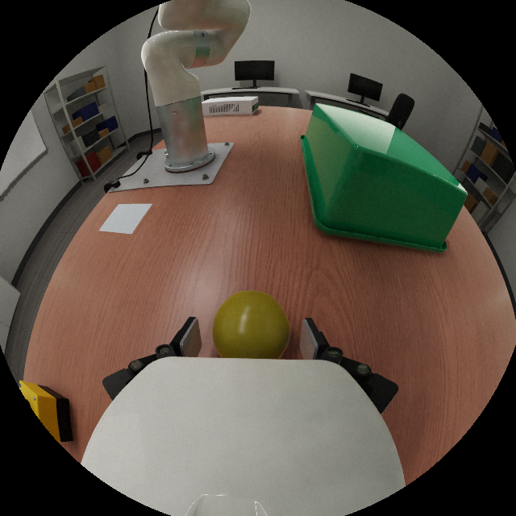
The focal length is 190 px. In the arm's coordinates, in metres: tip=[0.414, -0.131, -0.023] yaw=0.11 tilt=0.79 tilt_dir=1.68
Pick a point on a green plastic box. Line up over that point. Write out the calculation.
Green plastic box: pixel (371, 177)
Going straight down, the gripper lands at: (251, 333)
Gap right in the picture: about 0.147 m
Gap up in the picture: about 0.149 m
Picture right, in the arm's axes = (cos(yaw), sin(yaw)) = (cos(0.11), sin(0.11)) = (0.994, 0.110)
Picture up, in the arm's axes = (-sin(yaw), cos(yaw)) = (-0.110, 0.994)
Move = gap right * picture right + gap up * picture up = 0.147 * (0.994, 0.110) + 0.149 * (-0.110, 0.994) = (0.130, 0.164) m
New position = tip + move = (0.414, -0.131) + (0.130, 0.164) = (0.544, 0.033) m
Distance to move = sqrt(0.130^2 + 0.164^2) = 0.209 m
Lined up before the move (within 0.02 m)? 0.209 >= 0.02, so no
